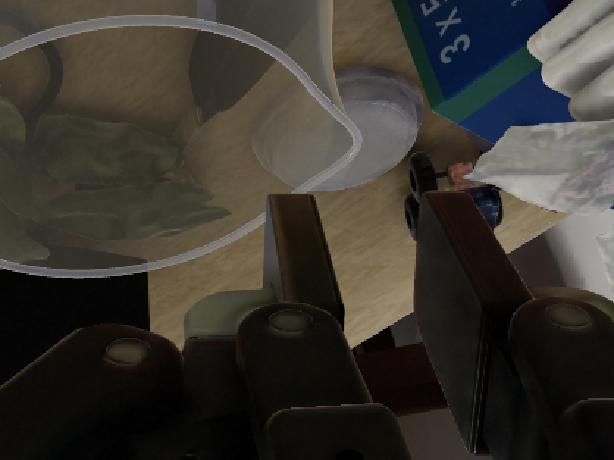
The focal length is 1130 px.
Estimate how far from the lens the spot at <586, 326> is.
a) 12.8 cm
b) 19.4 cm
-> a)
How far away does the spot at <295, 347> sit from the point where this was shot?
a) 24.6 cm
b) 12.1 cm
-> b)
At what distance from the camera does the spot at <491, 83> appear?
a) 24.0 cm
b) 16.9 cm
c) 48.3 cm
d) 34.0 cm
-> c)
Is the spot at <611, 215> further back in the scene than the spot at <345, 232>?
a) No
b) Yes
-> b)
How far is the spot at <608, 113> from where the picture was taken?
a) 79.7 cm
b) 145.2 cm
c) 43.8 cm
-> c)
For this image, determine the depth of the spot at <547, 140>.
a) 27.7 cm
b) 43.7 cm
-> b)
